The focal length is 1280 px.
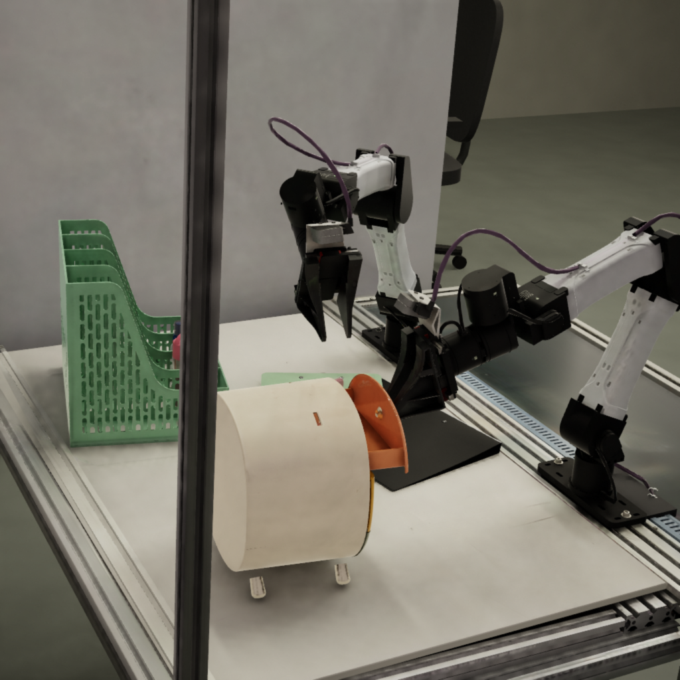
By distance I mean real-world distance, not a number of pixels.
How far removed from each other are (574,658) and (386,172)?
2.851 feet

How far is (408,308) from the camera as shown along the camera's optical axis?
1704mm

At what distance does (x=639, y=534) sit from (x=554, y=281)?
16.34 inches

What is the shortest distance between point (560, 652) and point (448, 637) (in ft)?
0.544

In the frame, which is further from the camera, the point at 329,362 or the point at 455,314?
the point at 455,314

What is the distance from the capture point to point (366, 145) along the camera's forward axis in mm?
2679

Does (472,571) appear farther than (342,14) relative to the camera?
No

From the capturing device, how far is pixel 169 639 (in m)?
1.609

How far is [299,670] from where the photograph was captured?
156.9cm

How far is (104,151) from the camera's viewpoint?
242.5cm

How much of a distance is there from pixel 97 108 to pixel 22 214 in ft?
0.795

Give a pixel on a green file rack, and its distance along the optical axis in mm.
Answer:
(91, 374), 2116 mm

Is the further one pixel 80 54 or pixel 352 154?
pixel 352 154

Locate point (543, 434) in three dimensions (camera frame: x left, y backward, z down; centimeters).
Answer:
(-35.0, -221.2, 16.3)

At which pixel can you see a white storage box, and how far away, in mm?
(283, 495), 1621 mm

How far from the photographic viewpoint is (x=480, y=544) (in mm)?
1863

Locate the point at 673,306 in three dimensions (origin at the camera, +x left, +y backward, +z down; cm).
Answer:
(-49.5, -190.9, -5.0)

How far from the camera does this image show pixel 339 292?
1.938m

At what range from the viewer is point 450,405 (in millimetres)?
2312
